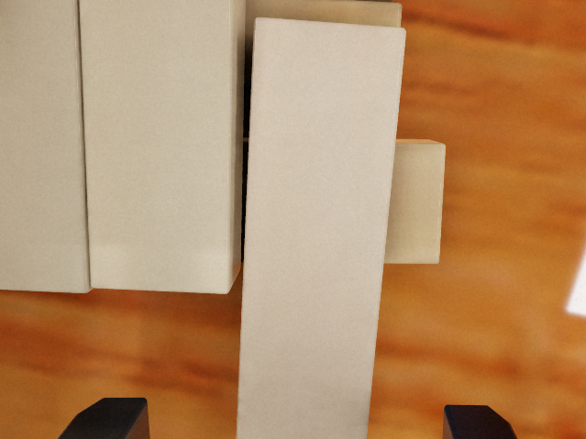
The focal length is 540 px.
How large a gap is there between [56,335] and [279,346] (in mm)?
79

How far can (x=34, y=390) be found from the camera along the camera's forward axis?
0.150 metres

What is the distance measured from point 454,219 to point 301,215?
0.193 feet

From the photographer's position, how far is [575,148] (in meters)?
0.129

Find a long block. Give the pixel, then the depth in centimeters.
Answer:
(302, 376), 9.6 centimeters

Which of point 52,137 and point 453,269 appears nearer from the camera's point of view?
point 52,137

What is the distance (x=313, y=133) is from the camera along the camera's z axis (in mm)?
88

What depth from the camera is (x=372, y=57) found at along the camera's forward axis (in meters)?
0.085

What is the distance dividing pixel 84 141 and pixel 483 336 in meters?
0.107

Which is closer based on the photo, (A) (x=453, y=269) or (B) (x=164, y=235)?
(B) (x=164, y=235)

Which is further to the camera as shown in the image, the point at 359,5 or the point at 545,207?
the point at 545,207

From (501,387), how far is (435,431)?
0.022 meters

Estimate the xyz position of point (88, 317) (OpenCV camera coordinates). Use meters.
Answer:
(-0.053, 0.026, 0.144)

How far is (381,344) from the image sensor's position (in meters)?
0.142

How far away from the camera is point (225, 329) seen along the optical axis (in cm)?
14.3

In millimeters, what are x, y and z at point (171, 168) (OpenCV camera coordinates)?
(-20, -8, 90)

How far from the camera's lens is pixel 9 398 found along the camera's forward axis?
150 millimetres

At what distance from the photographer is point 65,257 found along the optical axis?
3.70 inches
